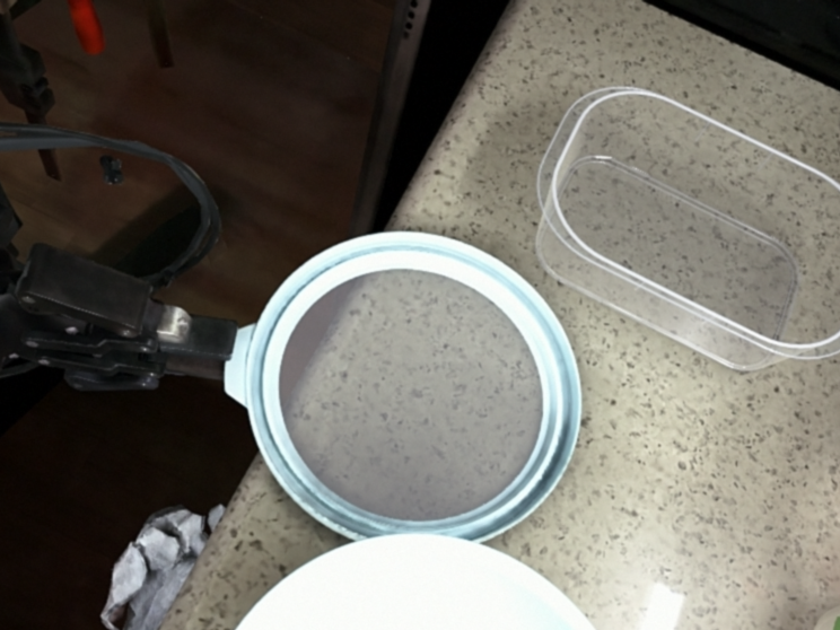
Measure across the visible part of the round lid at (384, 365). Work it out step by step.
Physical size ≈ 19.2 cm
Edges: (292, 273), (531, 512)
Size in pixels = √((531 − 292)² + (512 − 273)²) = 338 px
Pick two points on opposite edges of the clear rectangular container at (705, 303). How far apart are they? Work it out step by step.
Physical size ≈ 13.3 cm
Edges: (659, 331), (754, 140)
Size in pixels = √((754 − 659)² + (331 − 140)²) = 213 px
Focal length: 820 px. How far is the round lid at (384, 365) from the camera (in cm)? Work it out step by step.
Distance from the camera = focal length × physical size ÷ size in pixels = 820 × 19.2 ÷ 338 = 46.6 cm
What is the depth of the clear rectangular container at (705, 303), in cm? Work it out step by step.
Distance from the camera = focal length × physical size ÷ size in pixels = 820 × 13.3 ÷ 213 = 51.2 cm
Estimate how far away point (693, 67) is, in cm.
59.5
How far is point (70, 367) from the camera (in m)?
0.449
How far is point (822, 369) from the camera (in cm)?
51.3
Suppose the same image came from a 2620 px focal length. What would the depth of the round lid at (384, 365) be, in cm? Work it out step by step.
Distance from the camera = focal length × physical size ÷ size in pixels = 2620 × 19.2 ÷ 338 = 148.8 cm
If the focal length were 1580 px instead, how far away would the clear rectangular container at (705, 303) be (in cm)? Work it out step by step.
Distance from the camera = focal length × physical size ÷ size in pixels = 1580 × 13.3 ÷ 213 = 98.7 cm
